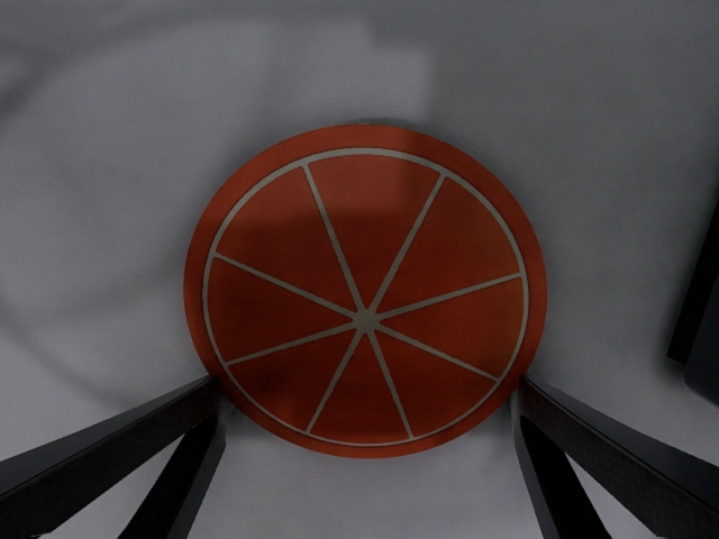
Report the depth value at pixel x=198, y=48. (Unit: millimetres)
Roughly 78mm.
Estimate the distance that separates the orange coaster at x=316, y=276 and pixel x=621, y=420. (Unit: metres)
That's roughly 0.109m.
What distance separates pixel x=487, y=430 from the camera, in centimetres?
Somewhere near 9.4cm.
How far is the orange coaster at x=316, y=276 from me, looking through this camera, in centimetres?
That's 7.8cm.
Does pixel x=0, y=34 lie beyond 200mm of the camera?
No.
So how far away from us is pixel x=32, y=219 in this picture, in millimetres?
Its depth is about 92mm.
